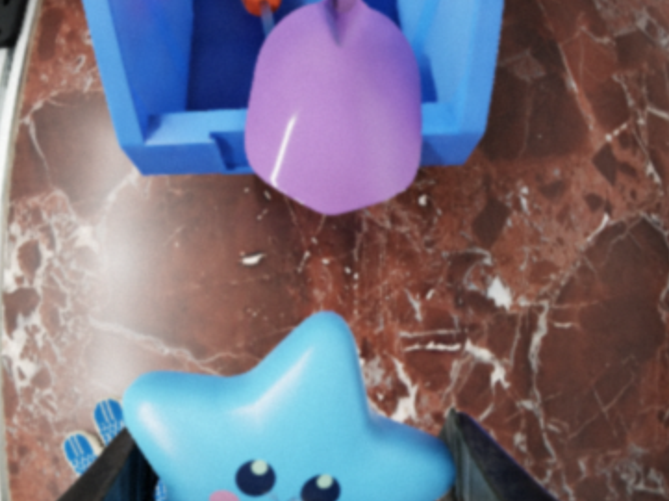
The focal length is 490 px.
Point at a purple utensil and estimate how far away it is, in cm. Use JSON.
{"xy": [312, 78], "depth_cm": 18.1}
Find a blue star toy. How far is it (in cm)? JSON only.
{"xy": [278, 487], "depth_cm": 7.4}
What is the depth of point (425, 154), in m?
0.204
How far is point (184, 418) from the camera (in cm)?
7.6
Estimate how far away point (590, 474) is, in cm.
24.4
